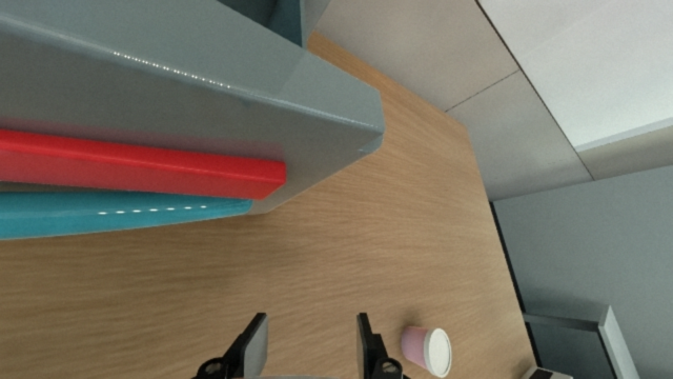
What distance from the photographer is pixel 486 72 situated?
0.589 meters

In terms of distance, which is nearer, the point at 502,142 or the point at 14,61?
the point at 14,61

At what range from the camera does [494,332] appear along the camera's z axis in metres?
0.505

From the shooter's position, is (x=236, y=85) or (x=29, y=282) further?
(x=29, y=282)

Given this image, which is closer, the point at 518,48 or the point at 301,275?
the point at 301,275

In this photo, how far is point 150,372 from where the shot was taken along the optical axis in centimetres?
16.7

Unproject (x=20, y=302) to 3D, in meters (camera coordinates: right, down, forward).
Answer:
(-0.210, 0.075, 0.142)

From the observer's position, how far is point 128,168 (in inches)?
2.85

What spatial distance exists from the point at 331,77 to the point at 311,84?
1.2 cm

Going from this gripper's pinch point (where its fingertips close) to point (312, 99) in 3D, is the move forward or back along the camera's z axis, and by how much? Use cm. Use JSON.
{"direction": "back", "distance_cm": 7.7}

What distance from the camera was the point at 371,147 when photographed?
0.114m

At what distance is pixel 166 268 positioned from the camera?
0.622ft

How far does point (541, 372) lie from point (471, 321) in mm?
295

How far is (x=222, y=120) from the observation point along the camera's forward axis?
0.214ft

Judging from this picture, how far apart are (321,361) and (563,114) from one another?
46.61 inches

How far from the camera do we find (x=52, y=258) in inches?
6.07

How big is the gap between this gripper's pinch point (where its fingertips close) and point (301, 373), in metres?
0.131

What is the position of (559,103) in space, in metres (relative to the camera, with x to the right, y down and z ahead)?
(0.800, -0.307, 0.763)

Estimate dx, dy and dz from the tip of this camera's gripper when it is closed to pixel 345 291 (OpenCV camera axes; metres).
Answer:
(0.029, 0.039, 0.145)

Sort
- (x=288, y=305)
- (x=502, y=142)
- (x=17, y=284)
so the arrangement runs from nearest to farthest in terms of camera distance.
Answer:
1. (x=17, y=284)
2. (x=288, y=305)
3. (x=502, y=142)

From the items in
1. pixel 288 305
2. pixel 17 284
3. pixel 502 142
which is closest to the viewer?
pixel 17 284

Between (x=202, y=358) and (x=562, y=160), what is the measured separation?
1989 mm

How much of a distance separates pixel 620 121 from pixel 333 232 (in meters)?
1.440

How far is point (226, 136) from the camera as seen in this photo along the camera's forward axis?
74mm

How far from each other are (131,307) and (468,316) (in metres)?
0.559

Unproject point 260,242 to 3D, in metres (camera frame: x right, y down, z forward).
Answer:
(-0.087, 0.061, 0.243)

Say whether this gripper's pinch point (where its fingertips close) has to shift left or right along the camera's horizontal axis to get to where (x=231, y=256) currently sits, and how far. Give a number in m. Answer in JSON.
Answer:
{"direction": "left", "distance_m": 0.093}
